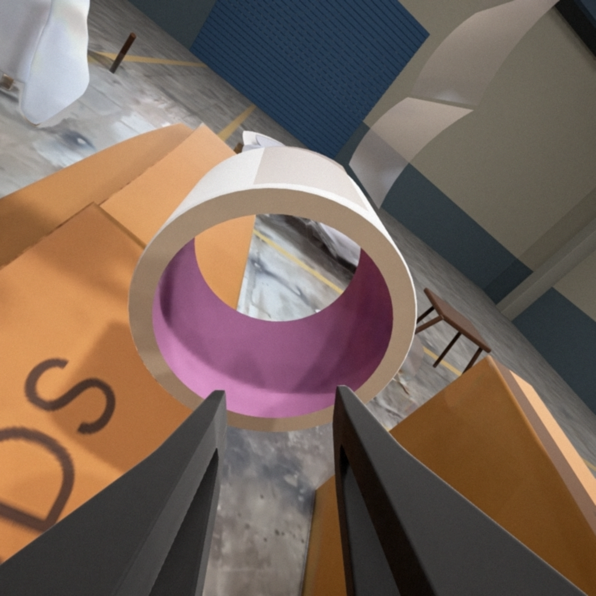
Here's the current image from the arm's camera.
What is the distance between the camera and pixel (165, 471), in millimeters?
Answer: That's 69 mm.
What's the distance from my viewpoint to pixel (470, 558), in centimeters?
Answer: Maybe 4.9 cm.
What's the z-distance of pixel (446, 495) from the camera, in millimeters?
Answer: Somewhere near 61 mm.
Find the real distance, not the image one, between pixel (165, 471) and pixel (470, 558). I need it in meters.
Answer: Roughly 0.047 m.
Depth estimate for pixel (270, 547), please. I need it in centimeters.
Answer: Approximately 110.5 cm.
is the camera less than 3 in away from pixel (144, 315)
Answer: no
